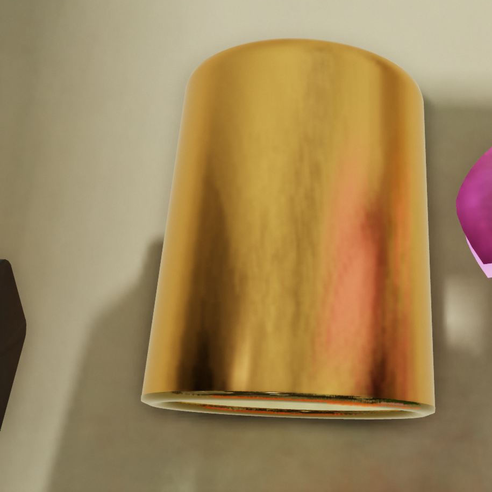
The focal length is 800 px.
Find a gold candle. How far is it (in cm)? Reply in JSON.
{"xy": [284, 158], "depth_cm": 13.0}
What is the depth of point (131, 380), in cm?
16.5
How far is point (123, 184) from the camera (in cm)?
17.4
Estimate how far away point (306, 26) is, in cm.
18.9
